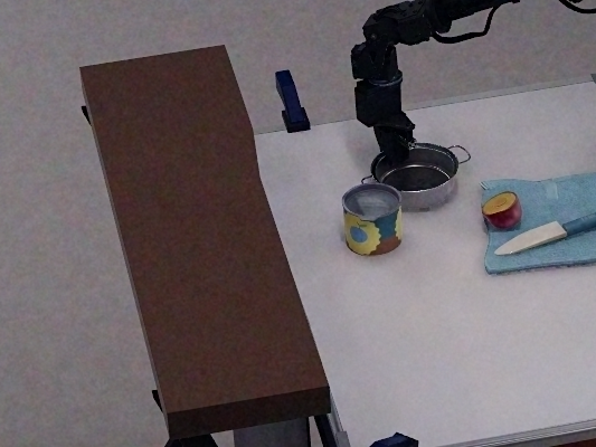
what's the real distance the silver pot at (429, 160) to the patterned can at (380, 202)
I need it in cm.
14
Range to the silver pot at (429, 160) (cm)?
323
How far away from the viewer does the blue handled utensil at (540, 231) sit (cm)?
310
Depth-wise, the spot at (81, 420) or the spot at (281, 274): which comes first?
spot at (281, 274)
